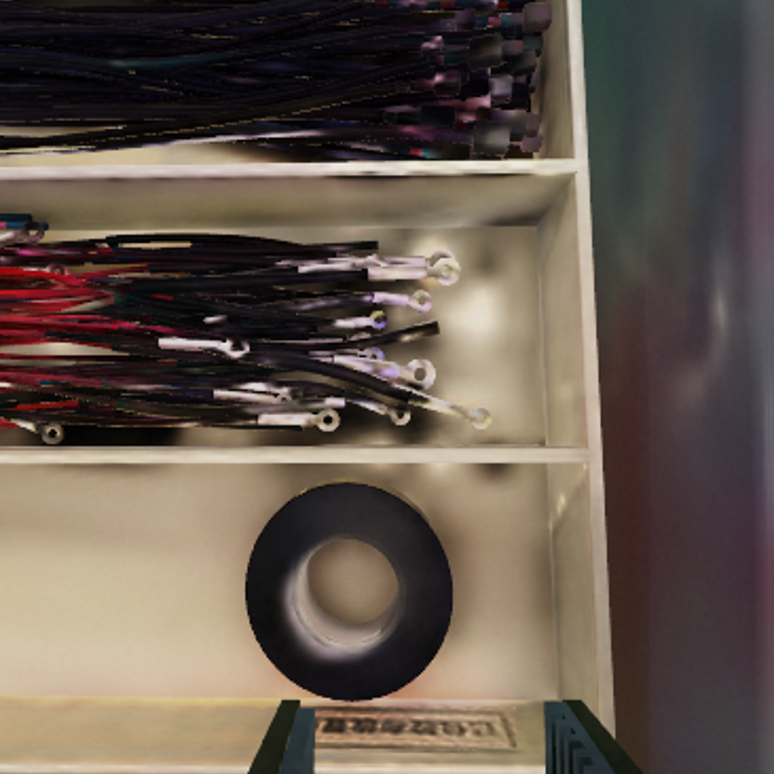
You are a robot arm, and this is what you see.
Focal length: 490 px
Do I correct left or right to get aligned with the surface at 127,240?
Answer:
That's left.
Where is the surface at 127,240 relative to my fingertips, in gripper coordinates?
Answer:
Move 10.9 cm to the left, 13.8 cm up and 9.3 cm forward.
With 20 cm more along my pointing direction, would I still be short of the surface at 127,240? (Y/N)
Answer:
N
